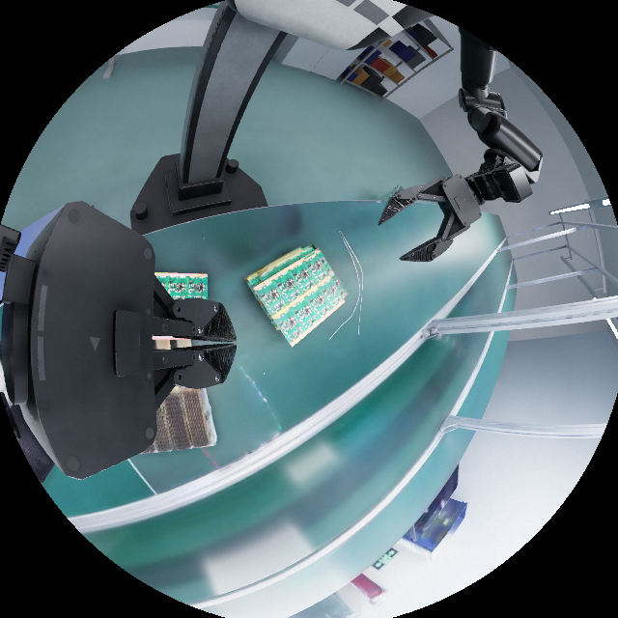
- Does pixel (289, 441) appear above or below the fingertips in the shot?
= below
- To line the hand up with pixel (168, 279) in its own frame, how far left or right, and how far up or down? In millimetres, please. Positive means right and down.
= -134, -82
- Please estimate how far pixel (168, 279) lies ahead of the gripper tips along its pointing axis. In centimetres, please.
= 4.7
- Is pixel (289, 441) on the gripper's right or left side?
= right
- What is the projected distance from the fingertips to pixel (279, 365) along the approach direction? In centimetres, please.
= 16.6
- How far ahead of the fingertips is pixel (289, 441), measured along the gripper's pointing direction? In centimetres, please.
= 16.7
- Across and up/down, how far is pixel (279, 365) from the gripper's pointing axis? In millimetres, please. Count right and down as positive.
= 4, 40
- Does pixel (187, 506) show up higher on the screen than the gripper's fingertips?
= no
